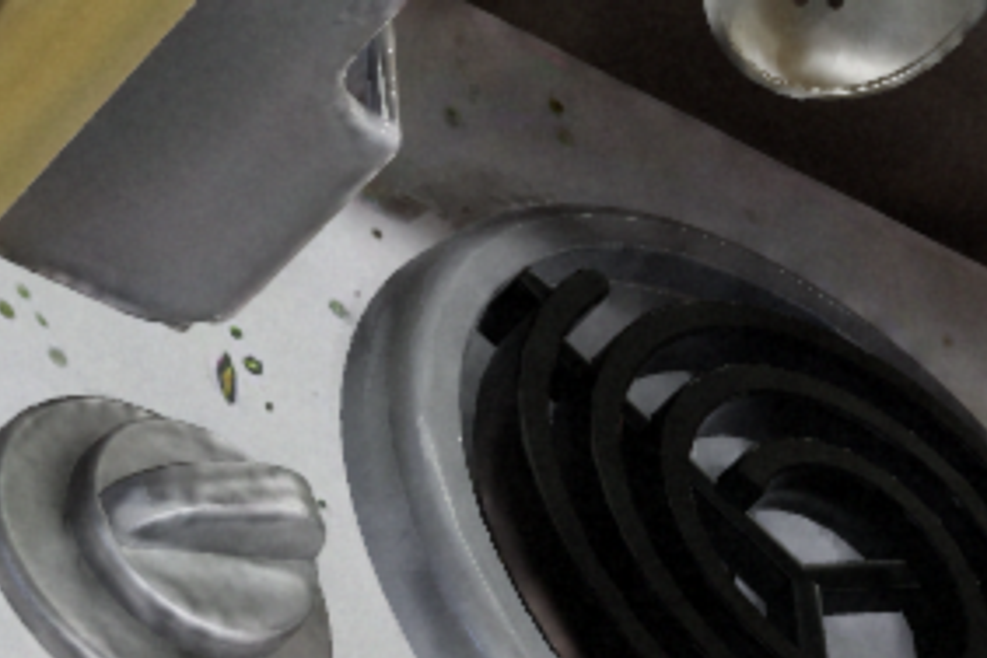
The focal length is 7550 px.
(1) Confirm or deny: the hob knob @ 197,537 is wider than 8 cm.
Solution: nope
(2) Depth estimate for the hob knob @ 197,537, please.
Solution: approximately 94.3 cm
